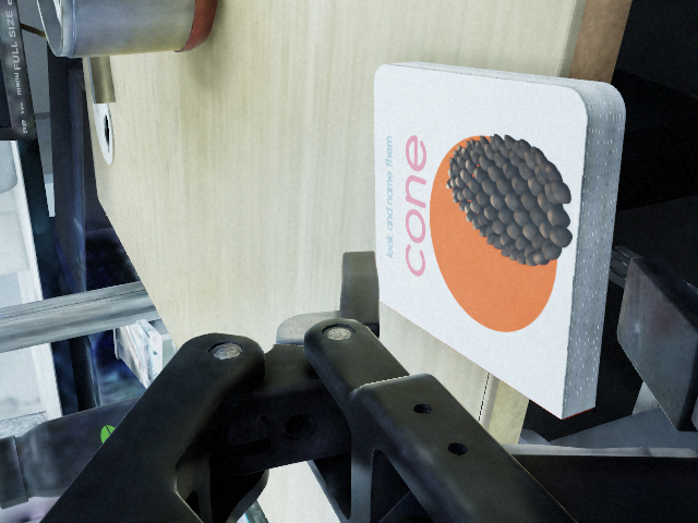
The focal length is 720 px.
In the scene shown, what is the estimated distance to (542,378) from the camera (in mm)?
202

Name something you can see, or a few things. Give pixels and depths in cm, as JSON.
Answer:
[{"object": "white book", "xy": [480, 155], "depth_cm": 20.8}]

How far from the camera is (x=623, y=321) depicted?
16.6 centimetres

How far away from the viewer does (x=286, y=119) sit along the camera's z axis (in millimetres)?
359

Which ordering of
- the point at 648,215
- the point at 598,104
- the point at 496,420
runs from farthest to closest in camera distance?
the point at 648,215 > the point at 496,420 > the point at 598,104

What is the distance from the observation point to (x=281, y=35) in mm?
346

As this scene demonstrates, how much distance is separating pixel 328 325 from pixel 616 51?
0.129m

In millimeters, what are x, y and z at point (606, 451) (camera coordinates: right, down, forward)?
(35, 26, 99)

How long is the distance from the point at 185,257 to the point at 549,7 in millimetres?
443

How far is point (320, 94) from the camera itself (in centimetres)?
32.1

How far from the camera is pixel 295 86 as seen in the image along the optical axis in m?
0.343

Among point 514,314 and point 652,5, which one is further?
point 652,5

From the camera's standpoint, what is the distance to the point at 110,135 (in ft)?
2.522

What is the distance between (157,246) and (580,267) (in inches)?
21.57

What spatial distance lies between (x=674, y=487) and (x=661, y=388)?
0.057 m

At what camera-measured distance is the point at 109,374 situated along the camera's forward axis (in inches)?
49.20

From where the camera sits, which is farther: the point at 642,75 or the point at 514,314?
the point at 642,75

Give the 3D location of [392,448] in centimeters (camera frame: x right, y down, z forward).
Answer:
(0.5, 2.4, 9.2)
